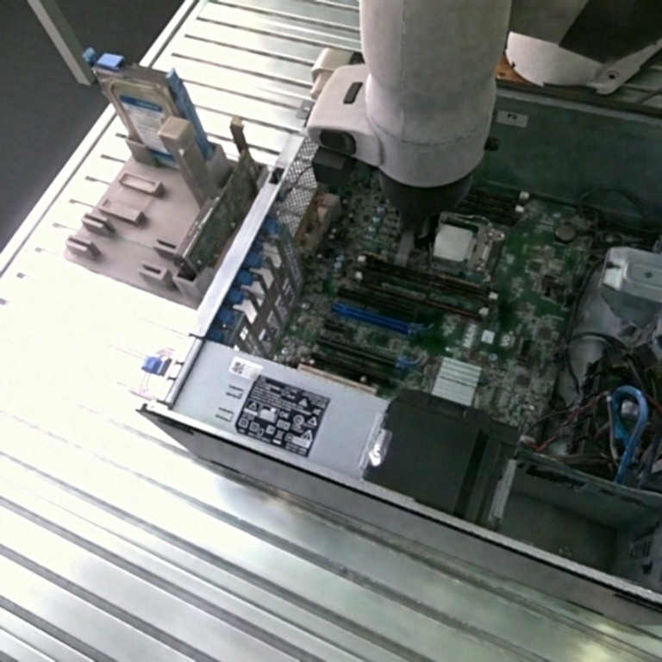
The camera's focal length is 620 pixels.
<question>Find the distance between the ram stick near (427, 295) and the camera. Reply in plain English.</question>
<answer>I'd say 65 centimeters.</answer>
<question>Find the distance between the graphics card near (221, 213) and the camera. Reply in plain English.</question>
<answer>I'd say 70 centimeters.</answer>
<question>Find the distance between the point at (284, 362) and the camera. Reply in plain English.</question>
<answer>I'd say 66 centimeters.</answer>
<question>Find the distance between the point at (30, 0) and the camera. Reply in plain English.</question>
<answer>I'd say 185 centimeters.</answer>
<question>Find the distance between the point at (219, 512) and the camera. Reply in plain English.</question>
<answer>I'd say 64 centimeters.</answer>
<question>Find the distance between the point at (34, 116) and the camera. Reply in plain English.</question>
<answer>I'd say 209 centimeters.</answer>
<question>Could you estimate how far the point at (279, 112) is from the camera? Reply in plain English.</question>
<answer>The point at (279, 112) sits about 84 centimeters away.</answer>
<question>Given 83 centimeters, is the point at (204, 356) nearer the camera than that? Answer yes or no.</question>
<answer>Yes</answer>
